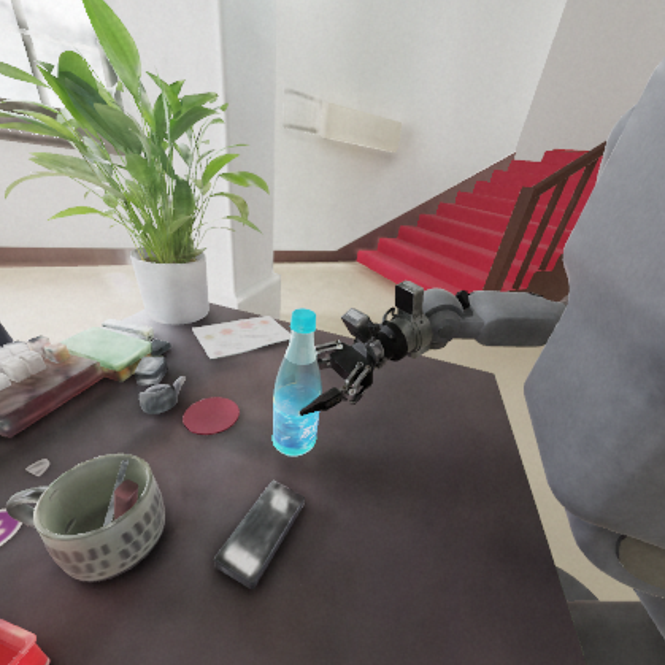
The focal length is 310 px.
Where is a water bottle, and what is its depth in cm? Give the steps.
Position in the image: (288, 395)
Endpoints: (274, 390), (318, 395)
Size in the image = √((318 − 274)² + (395 − 390)²) = 44 px
Real size ≈ 5.9 cm
Distance from the camera = focal length × real size / size in the image = 310 × 5.9 / 44 = 41.6 cm
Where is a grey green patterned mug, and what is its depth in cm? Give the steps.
Position in the image: (64, 513)
Endpoints: (69, 470), (118, 575)
Size in the image = √((118 − 69)² + (575 − 470)²) = 116 px
Real size ≈ 12.3 cm
Distance from the camera = focal length × real size / size in the image = 310 × 12.3 / 116 = 32.9 cm
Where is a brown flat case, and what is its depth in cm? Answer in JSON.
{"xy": [19, 402], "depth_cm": 45.6}
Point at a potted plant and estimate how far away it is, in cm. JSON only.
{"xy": [159, 261], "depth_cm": 74.1}
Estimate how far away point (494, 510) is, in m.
0.469
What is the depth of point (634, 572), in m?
0.268
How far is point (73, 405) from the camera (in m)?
0.513
